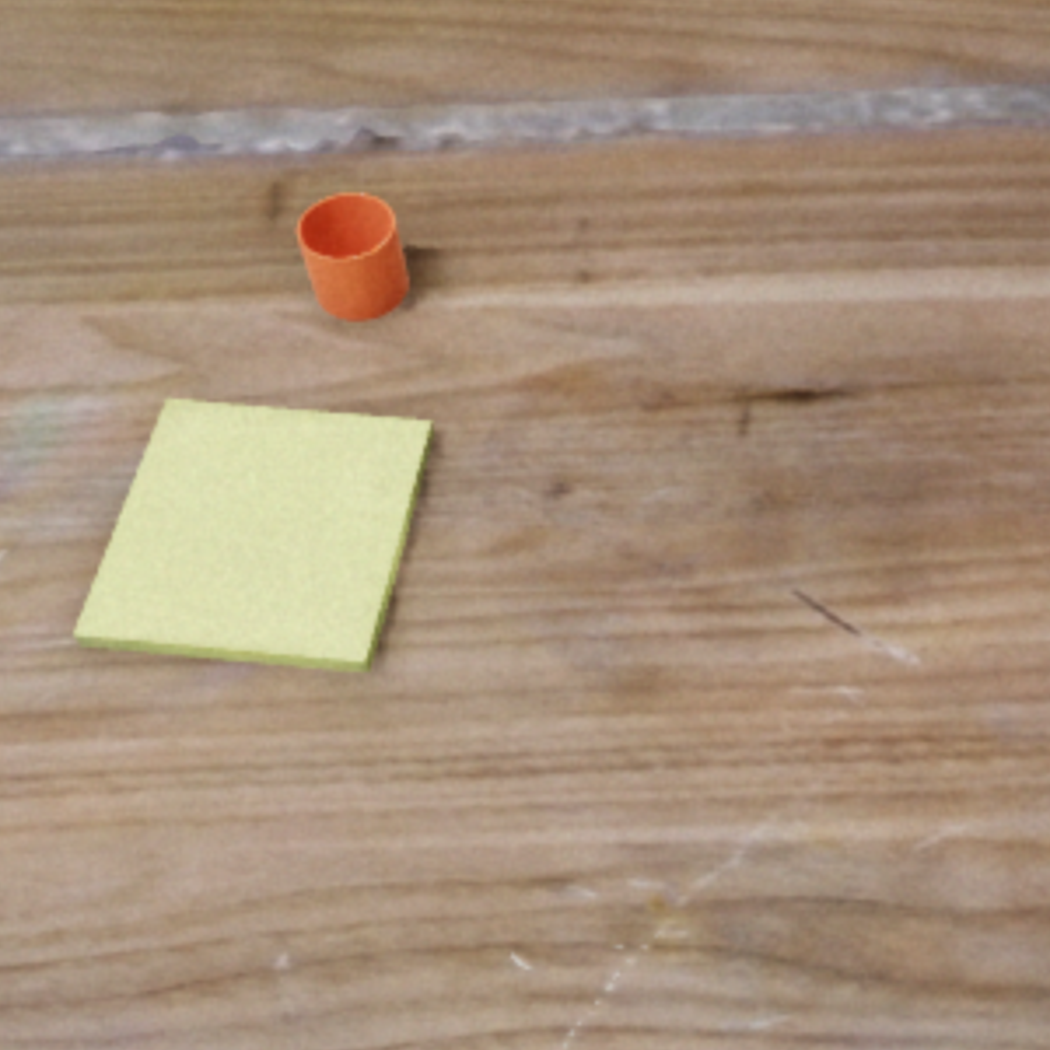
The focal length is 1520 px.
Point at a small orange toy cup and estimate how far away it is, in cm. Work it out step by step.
Location: (369, 274)
Edges: (338, 196), (369, 318)
Size in pixels = √((369 − 338)² + (318 − 196)²) = 126 px
Physical size ≈ 3.6 cm
Depth = focal length × physical size ÷ size in pixels = 1520 × 3.6 ÷ 126 = 43.4 cm
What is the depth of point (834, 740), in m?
0.37
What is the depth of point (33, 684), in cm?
38.0
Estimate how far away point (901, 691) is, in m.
0.38
